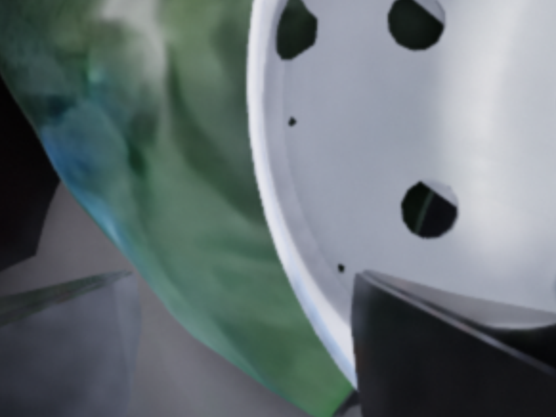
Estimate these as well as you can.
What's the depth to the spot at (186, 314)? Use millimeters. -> Its depth is about 250 mm.
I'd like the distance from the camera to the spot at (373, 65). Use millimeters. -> Looks like 218 mm.
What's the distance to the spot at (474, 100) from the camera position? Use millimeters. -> 221 mm from the camera.
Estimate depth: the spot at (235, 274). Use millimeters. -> I'd estimate 228 mm.
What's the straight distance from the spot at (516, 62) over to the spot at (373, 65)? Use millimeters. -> They're about 40 mm apart.
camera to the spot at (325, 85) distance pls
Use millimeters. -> I'd say 217 mm.
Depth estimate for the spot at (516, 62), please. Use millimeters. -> 222 mm, roughly.
